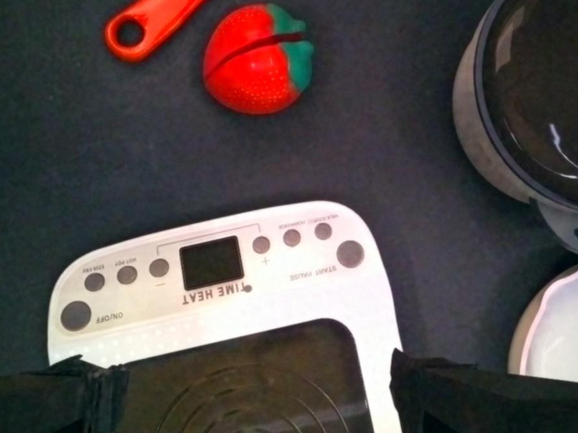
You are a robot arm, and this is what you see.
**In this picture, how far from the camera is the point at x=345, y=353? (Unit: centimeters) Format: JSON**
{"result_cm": 25.7}

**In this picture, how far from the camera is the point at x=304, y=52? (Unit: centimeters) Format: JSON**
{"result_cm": 26.0}

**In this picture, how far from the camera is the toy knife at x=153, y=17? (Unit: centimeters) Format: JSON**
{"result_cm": 28.9}

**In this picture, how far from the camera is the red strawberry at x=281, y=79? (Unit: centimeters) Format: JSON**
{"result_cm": 25.5}

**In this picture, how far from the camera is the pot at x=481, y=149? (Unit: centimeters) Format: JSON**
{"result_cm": 26.2}

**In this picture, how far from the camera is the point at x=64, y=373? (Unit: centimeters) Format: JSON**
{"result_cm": 12.1}

